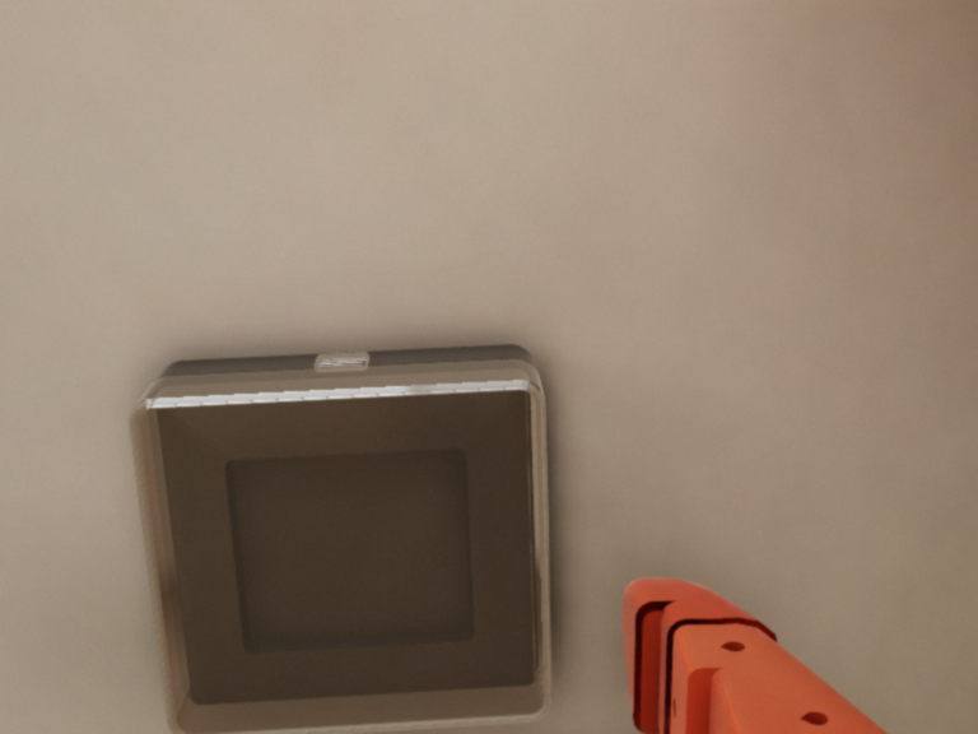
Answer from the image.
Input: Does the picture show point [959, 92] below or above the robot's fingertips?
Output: In the picture, point [959, 92] is above the robot's fingertips.
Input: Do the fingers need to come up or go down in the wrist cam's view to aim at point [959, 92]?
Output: Looks like up.
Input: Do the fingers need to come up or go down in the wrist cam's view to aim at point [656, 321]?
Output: Looks like up.
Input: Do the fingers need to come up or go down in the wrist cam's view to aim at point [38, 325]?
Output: Looks like up.
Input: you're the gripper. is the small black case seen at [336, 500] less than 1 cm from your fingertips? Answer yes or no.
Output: No.
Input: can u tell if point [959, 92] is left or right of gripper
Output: My answer: right.
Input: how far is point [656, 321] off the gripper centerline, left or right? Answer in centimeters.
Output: Close to 2.2 cm to the right.
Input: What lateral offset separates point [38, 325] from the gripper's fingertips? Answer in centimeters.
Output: Maybe 5.2 cm to the left.
